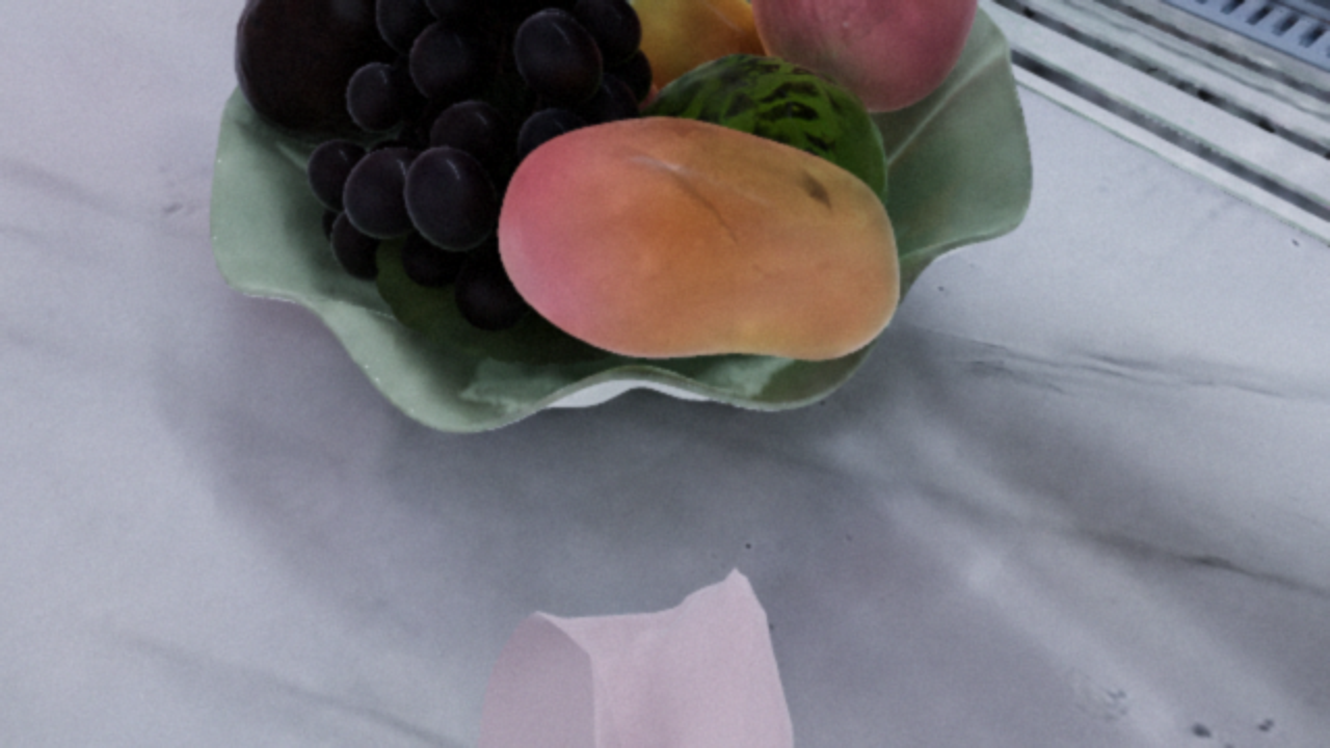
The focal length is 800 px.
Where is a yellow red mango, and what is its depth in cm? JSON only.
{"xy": [682, 196], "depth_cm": 14.2}
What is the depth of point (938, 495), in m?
0.219
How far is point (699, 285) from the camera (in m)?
0.145
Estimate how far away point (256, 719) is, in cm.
19.5
